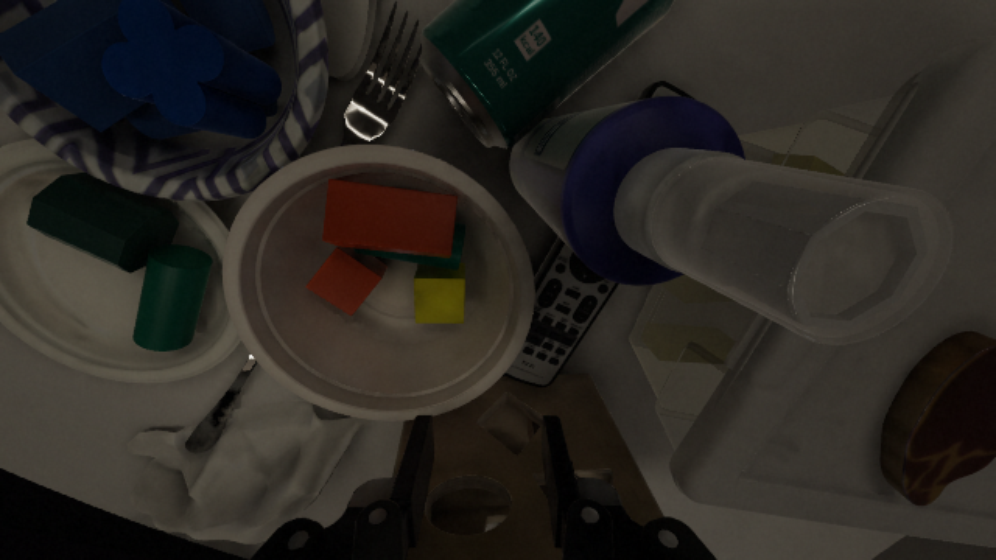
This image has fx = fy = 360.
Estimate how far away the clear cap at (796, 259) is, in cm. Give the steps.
True size ≈ 2.2 cm
Opposite edges: (785, 327), (812, 171)
Size in the image = √((812 - 785)² + (327 - 171)²) = 158 px
Depth = focal length · true size / size in the image = 360 · 2.2 / 158 = 5.0 cm
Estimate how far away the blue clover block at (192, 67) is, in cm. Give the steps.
True size ≈ 3.6 cm
Opposite edges: (165, 116), (212, 31)
Size in the image = √((212 - 165)² + (116 - 31)²) = 97 px
Depth = focal length · true size / size in the image = 360 · 3.6 / 97 = 13.4 cm
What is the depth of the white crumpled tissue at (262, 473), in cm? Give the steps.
True size ≈ 15.2 cm
Opposite edges: (131, 499), (340, 458)
Size in the image = √((340 - 131)² + (499 - 458)²) = 213 px
Depth = focal length · true size / size in the image = 360 · 15.2 / 213 = 25.7 cm
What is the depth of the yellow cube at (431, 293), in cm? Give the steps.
True size ≈ 3.0 cm
Opposite edges: (413, 293), (465, 293)
Size in the image = 465 - 413 = 52 px
Depth = focal length · true size / size in the image = 360 · 3.0 / 52 = 20.8 cm
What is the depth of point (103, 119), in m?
0.155
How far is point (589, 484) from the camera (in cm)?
11.1
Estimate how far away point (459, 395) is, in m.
0.211
